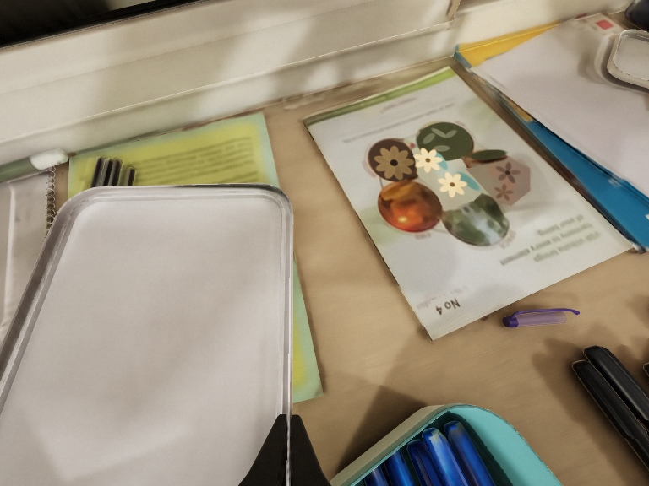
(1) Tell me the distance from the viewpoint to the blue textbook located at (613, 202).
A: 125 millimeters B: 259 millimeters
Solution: B: 259 millimeters
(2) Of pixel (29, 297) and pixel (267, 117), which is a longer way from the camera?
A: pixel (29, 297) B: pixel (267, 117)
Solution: B: pixel (267, 117)
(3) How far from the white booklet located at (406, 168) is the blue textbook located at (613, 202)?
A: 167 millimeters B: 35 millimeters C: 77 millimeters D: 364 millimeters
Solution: A: 167 millimeters
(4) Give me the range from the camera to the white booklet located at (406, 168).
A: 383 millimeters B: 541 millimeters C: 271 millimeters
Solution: C: 271 millimeters
